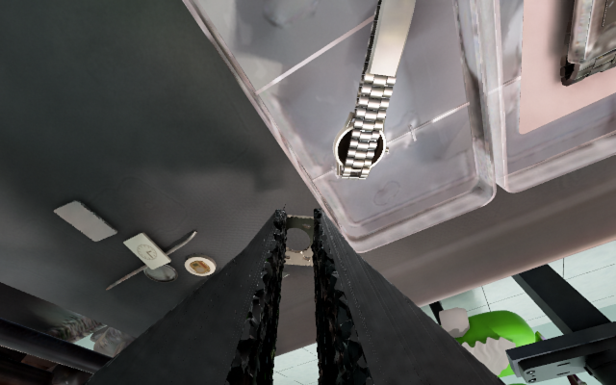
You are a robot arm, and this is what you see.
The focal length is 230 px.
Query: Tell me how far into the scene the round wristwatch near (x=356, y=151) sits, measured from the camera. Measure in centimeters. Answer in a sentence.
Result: The camera is separated from the round wristwatch near (x=356, y=151) by 11.6 cm.
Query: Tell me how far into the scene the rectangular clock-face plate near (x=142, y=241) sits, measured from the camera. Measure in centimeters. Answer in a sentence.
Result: The camera is separated from the rectangular clock-face plate near (x=142, y=241) by 15.5 cm.
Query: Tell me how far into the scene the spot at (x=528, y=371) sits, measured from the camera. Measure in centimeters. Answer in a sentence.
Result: The camera is separated from the spot at (x=528, y=371) by 29.1 cm.
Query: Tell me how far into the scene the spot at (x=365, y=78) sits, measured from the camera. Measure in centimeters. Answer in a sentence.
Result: The camera is separated from the spot at (x=365, y=78) by 9.8 cm.
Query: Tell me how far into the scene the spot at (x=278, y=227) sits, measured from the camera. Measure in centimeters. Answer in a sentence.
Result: The camera is separated from the spot at (x=278, y=227) by 7.8 cm.
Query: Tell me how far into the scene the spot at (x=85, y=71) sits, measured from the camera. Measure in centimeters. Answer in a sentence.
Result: The camera is separated from the spot at (x=85, y=71) by 10.1 cm.
